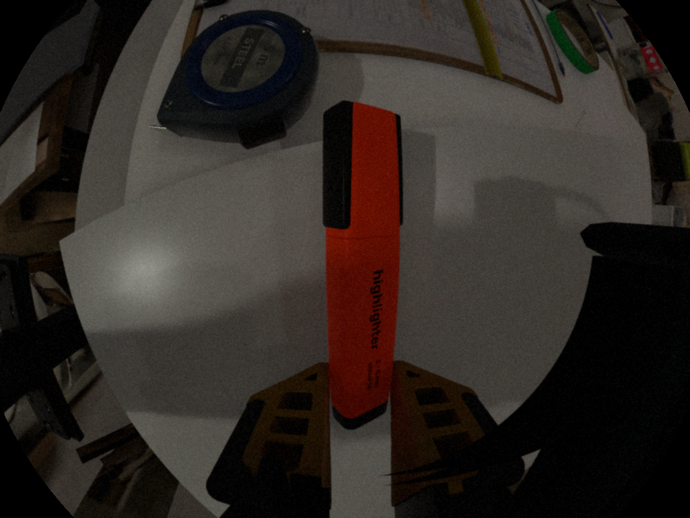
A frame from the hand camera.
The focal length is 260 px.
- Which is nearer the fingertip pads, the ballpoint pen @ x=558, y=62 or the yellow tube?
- The yellow tube.
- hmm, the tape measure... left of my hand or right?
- Left.
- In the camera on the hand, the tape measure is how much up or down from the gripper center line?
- Up: 107mm.
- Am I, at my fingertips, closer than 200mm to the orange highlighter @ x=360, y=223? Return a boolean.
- True
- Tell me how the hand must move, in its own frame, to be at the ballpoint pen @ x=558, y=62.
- Right: 213mm; up: 190mm; forward: 163mm.
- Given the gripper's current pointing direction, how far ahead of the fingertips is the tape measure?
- 48mm.
